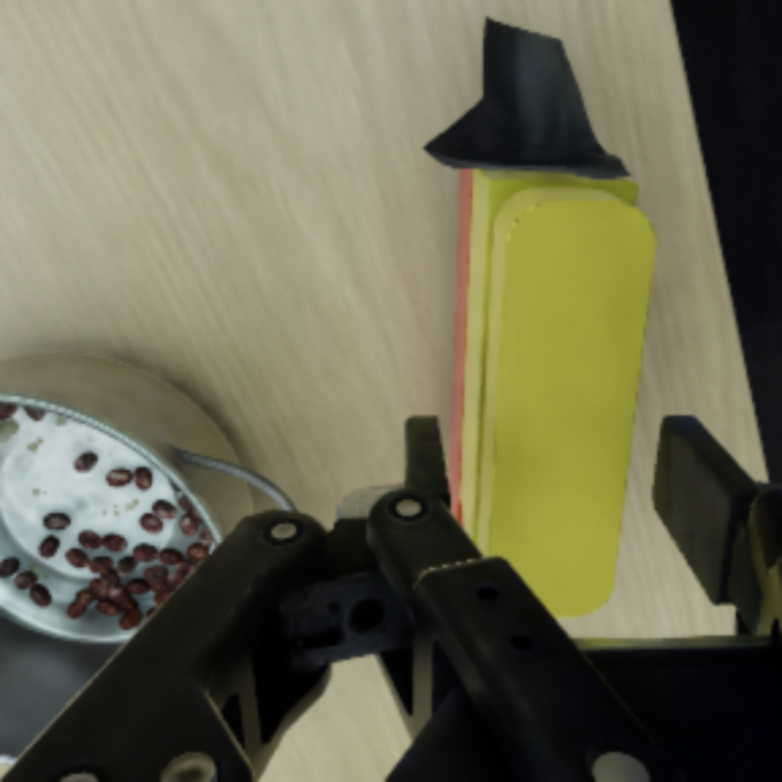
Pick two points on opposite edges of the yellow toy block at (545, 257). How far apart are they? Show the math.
Real size ≈ 13.6 cm
Edges: (523, 30), (582, 615)
Apparent size = √((582 − 523)² + (615 − 30)²) = 588 px
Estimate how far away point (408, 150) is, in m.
0.234
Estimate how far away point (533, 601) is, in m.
0.092
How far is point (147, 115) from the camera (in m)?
0.229
